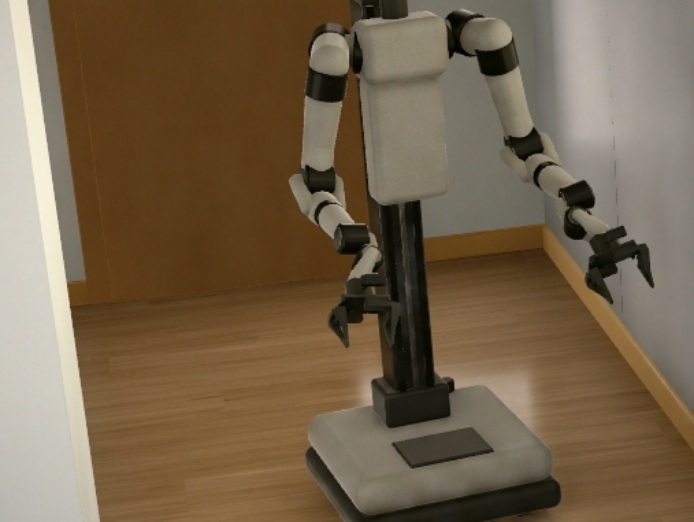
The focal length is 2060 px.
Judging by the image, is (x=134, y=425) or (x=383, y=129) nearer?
(x=383, y=129)

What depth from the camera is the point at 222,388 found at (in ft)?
18.784

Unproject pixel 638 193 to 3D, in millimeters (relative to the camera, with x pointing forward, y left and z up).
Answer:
(5329, -754, 174)

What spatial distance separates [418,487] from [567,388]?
1.005 m

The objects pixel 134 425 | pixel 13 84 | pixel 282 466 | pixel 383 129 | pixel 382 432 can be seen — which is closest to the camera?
pixel 13 84

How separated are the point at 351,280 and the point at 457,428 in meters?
0.820

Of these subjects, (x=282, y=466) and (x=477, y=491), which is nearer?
(x=477, y=491)

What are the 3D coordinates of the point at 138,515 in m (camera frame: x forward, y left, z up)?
(4.978, 0.503, -0.615)

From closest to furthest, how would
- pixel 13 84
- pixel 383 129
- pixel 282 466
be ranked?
pixel 13 84 < pixel 383 129 < pixel 282 466

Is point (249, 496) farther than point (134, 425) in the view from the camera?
No

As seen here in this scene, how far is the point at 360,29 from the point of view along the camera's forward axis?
444.7 cm

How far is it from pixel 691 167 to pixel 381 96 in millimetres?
793

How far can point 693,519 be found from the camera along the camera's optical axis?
184.56 inches

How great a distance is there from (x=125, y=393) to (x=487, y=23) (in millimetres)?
1837

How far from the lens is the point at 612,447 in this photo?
5110 millimetres

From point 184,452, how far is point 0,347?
80.10 inches

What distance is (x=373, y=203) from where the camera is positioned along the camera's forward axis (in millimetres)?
4752

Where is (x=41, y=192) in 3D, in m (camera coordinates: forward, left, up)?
(3.408, 0.505, 0.113)

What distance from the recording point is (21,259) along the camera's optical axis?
328.1cm

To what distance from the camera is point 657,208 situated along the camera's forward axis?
5149 millimetres

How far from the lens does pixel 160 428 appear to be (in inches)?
216.19

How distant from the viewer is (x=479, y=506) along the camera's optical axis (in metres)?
4.655

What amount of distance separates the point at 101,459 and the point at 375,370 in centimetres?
85.6
